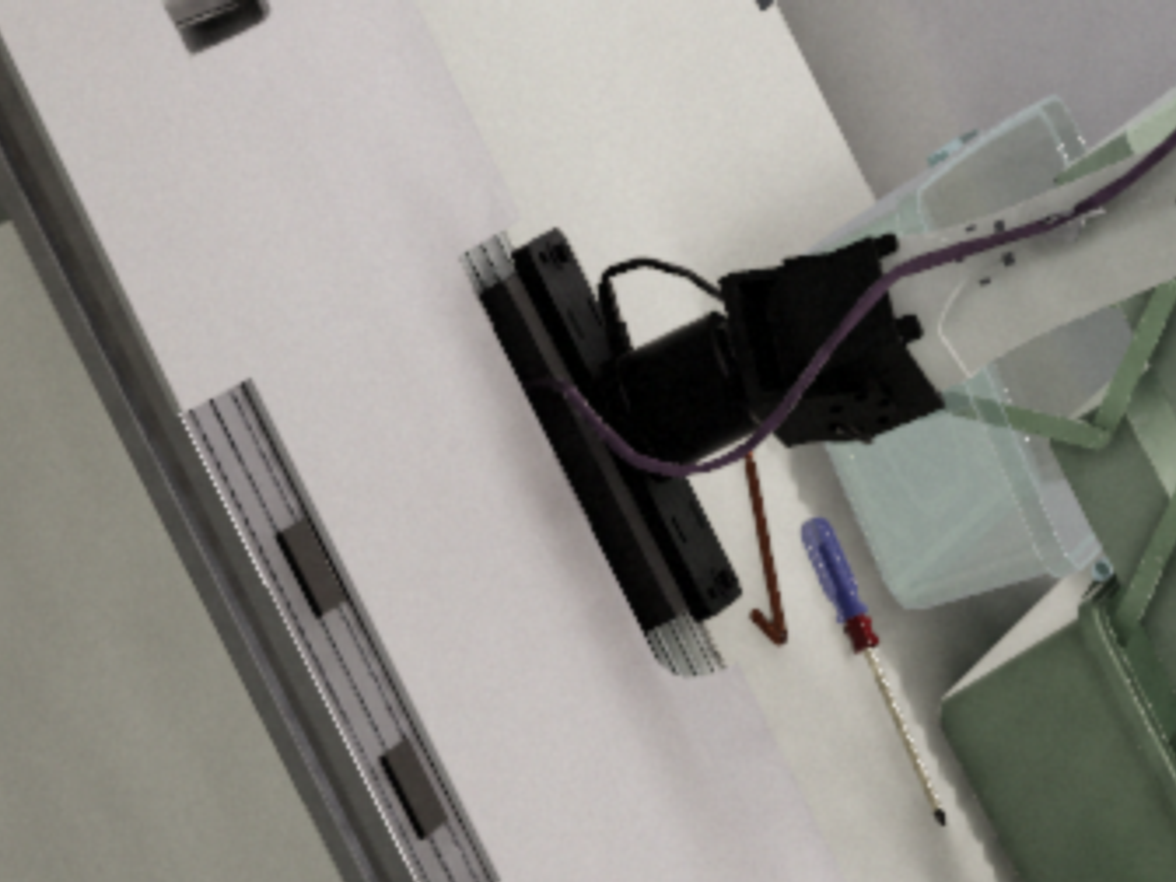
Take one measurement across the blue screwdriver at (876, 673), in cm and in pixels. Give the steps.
Real span ≈ 17.3 cm
Edge pixels: (810, 518), (942, 825)
Apparent span = √((942 - 810)² + (825 - 518)²) = 334 px
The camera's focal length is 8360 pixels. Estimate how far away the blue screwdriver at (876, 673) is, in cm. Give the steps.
Distance from the camera = focal length × real span / apparent span = 8360 × 17.3 / 334 = 433.0 cm
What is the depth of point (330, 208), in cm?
381.1
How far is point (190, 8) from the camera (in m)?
3.775
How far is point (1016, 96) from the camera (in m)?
4.783
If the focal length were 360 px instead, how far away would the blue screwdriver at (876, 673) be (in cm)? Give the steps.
Distance from the camera = focal length × real span / apparent span = 360 × 17.3 / 334 = 18.6 cm
